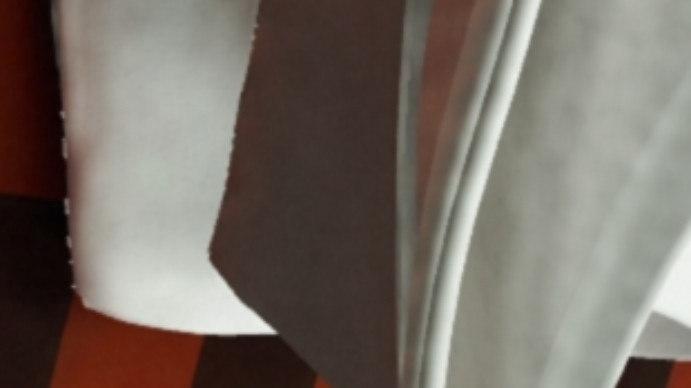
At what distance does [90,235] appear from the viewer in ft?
1.163

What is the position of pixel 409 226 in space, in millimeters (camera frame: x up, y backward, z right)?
(-4, -220, 7)

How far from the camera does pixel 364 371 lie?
0.250m

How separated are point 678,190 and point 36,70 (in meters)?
0.248

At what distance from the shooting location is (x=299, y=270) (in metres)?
0.268

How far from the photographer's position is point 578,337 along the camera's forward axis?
0.142m

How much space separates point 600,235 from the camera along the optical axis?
14.1cm

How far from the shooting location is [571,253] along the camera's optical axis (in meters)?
0.146

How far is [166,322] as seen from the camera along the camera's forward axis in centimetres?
35.6

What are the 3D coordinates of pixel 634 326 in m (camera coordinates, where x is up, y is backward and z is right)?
(-0.009, -0.137, 0.020)

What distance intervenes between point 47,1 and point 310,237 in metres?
0.119

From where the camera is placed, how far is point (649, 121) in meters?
0.139

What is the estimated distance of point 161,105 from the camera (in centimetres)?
34.7

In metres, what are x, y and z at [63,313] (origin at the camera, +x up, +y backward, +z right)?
(-0.023, -0.392, -0.054)
